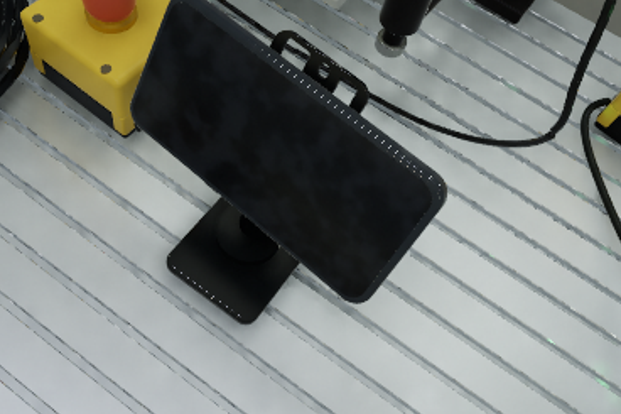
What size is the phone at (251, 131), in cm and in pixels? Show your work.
Actual span ≈ 14.8 cm
Opposite edges: (148, 54), (409, 249)
Apparent span = √((409 - 148)² + (249 - 54)²) = 326 px
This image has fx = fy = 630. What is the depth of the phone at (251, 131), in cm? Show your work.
Depth = focal length × actual span / apparent span = 630 × 14.8 / 326 = 28.6 cm
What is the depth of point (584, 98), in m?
0.442
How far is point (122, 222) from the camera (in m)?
0.346
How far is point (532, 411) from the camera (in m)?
0.325
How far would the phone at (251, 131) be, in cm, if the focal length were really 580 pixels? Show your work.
Depth = focal length × actual span / apparent span = 580 × 14.8 / 326 = 26.3 cm
